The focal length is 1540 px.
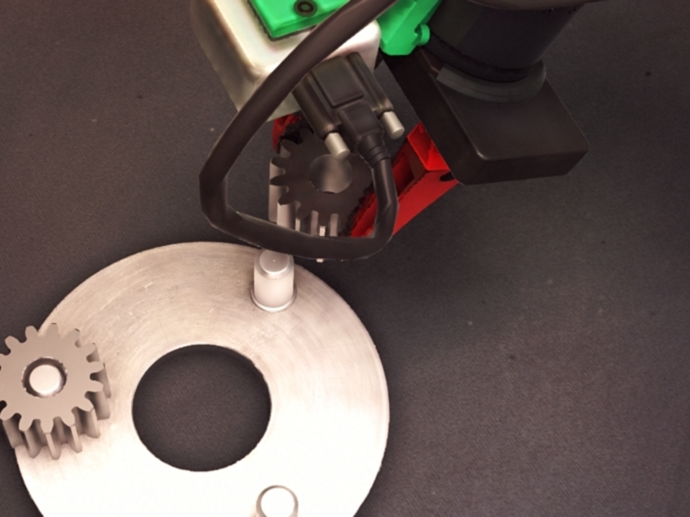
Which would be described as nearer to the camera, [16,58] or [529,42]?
[529,42]

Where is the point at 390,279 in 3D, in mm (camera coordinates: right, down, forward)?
(18, 8, 598)

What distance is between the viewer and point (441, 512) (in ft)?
1.817

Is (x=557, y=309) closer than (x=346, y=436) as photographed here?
No

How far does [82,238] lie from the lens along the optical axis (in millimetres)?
600

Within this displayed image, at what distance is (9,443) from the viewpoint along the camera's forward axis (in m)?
0.545

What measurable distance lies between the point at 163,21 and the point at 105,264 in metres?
0.118

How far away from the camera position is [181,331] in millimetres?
574

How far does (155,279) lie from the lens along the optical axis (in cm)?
58.4

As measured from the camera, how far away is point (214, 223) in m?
0.321

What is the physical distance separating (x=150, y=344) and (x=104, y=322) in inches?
0.77

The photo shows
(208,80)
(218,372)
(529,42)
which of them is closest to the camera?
(529,42)

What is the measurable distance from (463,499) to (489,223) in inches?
4.58

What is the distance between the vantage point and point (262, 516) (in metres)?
0.516

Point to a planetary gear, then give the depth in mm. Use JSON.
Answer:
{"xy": [83, 393], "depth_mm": 531}

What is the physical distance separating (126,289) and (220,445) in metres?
0.071

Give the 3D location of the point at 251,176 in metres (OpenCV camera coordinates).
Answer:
(-0.038, -0.033, 0.617)

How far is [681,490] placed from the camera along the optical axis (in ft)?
1.845
